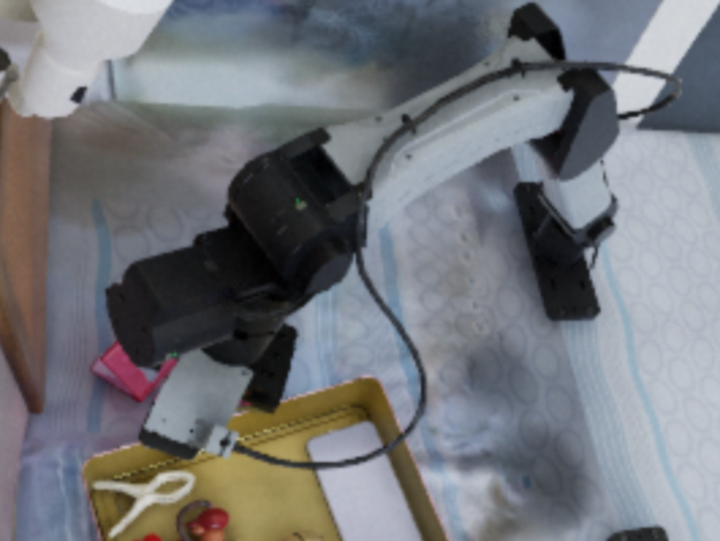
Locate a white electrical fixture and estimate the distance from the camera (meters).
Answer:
(44, 58), 0.499 meters

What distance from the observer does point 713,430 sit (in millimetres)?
935

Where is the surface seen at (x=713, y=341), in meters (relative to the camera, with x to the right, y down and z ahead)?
(0.465, 0.093, 1.008)

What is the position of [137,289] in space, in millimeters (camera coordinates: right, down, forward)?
(-128, 14, 524)

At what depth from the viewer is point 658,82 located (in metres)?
1.140

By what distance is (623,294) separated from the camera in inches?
40.24

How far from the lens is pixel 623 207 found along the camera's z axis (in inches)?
43.41

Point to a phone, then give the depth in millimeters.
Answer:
(360,520), 789 millimeters

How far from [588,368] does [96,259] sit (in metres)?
0.557

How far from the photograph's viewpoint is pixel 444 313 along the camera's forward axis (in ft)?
3.116

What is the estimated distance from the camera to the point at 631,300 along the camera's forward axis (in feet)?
3.346

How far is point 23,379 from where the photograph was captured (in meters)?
0.753

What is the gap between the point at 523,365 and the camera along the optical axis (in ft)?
3.073
